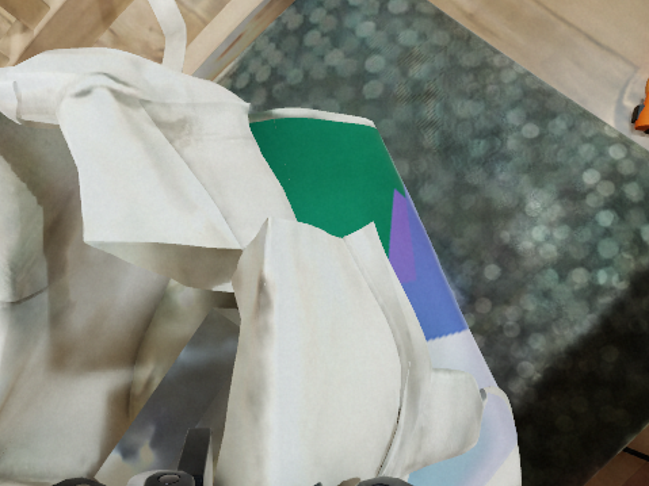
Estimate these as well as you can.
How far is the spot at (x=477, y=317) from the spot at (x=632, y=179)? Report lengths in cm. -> around 14.1 cm
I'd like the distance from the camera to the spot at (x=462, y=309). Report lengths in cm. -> around 46.5 cm
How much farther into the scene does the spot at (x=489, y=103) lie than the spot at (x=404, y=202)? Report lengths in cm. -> around 15.5 cm
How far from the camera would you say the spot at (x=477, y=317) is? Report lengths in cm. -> around 46.3 cm
